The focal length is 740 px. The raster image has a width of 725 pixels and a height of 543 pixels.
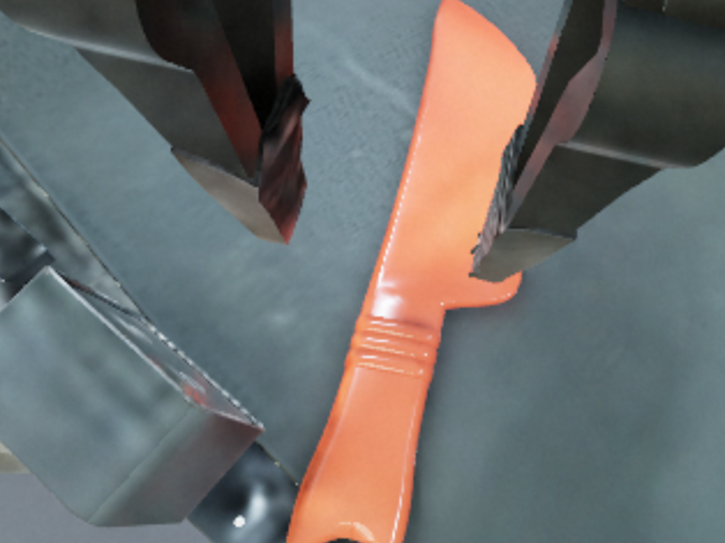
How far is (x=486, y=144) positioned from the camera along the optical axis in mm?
222

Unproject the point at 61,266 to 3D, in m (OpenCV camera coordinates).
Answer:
(-0.076, -0.002, 0.211)

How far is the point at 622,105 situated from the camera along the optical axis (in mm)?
82

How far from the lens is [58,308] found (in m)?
0.148

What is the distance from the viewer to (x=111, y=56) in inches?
4.20

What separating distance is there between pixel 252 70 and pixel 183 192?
3.59 inches

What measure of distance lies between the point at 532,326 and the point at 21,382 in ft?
0.391

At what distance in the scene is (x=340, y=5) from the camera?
0.253 metres

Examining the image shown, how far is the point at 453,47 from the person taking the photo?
24.0 cm

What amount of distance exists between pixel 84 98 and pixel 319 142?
6.9cm

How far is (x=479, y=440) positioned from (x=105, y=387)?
0.089m

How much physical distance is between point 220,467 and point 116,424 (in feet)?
0.114

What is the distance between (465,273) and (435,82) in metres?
0.068

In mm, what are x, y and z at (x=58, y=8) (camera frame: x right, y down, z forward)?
(-33, -30, 91)

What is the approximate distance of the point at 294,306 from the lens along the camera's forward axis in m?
0.203

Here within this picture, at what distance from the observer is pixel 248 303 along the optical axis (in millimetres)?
204

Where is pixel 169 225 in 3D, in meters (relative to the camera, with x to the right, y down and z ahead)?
(-0.050, -0.013, 0.215)

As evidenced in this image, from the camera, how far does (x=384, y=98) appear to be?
23.5 cm
